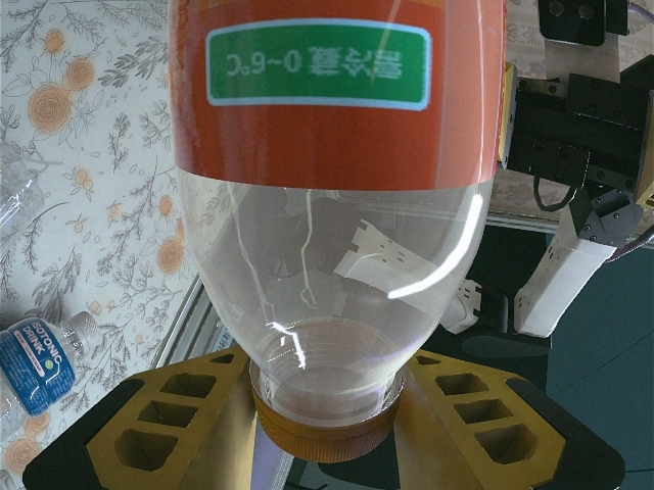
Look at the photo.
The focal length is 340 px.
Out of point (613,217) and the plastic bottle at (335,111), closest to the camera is the plastic bottle at (335,111).
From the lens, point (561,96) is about 16 cm away.
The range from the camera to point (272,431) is 7 cm.
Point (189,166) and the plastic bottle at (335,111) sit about 2 cm from each other.
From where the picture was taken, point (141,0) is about 23 cm away.
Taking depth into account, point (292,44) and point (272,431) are 8 cm apart.
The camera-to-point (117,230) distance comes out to 27 cm.
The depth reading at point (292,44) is 3 cm.
